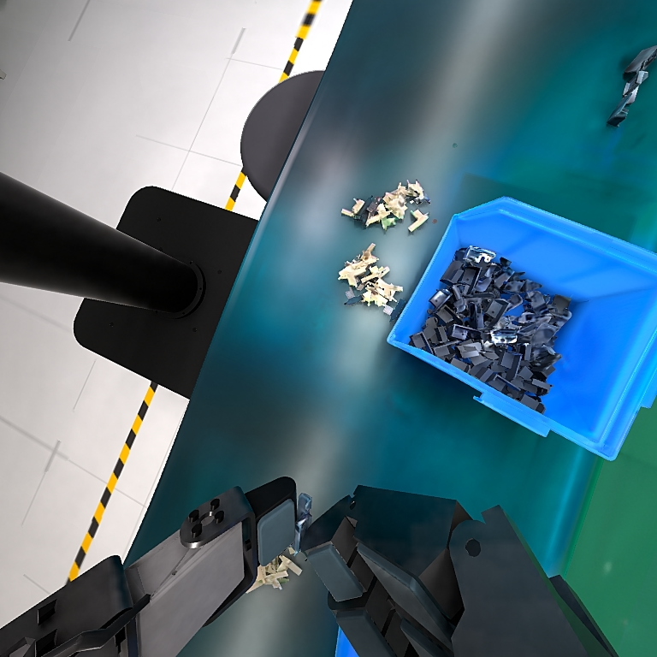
Question: Please tell me the depth of the spot at pixel 29,436 as seen from the camera.
Answer: Its depth is about 107.0 centimetres.

Question: Who's farther from the camera here, the spot at pixel 257,98 or the dark grey housing at 511,360?
Answer: Farther: the spot at pixel 257,98

Question: Need to know the nearer one: the spot at pixel 415,644 or the spot at pixel 392,241.
Answer: Closer: the spot at pixel 415,644

Question: The spot at pixel 581,310 is how far from the camera?
Answer: The camera is 15.9 centimetres from the spot at pixel 581,310.

Question: Which is further off, the spot at pixel 465,292 or the spot at pixel 179,174?
Answer: The spot at pixel 179,174, by depth.

Question: Straight-line distance, the spot at pixel 257,98 to the dark grey housing at 511,360?
Answer: My estimate is 170.8 centimetres.

Question: how far is it the spot at pixel 415,644 to the spot at pixel 581,310
Answer: The distance is about 23.3 centimetres.

